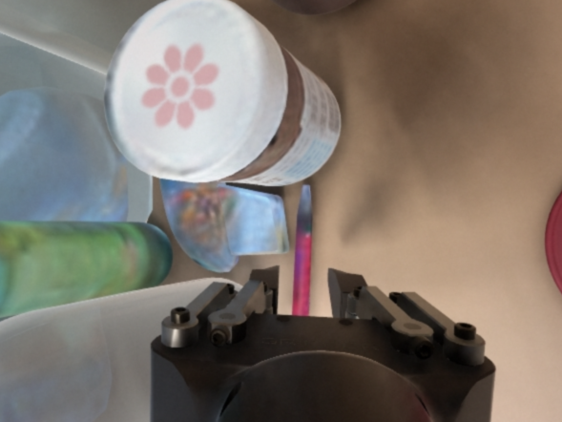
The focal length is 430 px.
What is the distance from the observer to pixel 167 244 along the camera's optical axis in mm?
301

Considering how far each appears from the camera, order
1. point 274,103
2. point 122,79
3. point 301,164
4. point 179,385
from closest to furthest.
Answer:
point 179,385 < point 274,103 < point 122,79 < point 301,164

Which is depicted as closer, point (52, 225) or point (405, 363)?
point (405, 363)

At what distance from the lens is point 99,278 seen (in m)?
0.246

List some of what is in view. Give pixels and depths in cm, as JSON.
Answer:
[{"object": "pink pen", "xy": [302, 272], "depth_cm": 25.5}, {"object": "light blue packet", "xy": [245, 217], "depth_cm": 26.7}]

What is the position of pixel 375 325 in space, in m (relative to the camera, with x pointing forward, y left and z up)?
(0.140, -0.030, -0.036)

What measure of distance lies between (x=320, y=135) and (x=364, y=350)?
12.6 cm

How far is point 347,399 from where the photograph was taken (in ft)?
0.249

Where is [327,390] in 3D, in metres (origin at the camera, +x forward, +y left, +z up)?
(0.079, -0.008, -0.032)

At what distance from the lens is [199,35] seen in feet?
0.574

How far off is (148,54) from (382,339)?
0.149 m

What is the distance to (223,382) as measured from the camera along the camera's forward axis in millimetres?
103

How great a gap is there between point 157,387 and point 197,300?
0.093 feet

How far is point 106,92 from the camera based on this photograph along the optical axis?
0.641ft

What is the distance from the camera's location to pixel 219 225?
27.1 cm

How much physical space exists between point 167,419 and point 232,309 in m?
0.033

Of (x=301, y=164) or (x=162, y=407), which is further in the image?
(x=301, y=164)

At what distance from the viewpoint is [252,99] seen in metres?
0.163
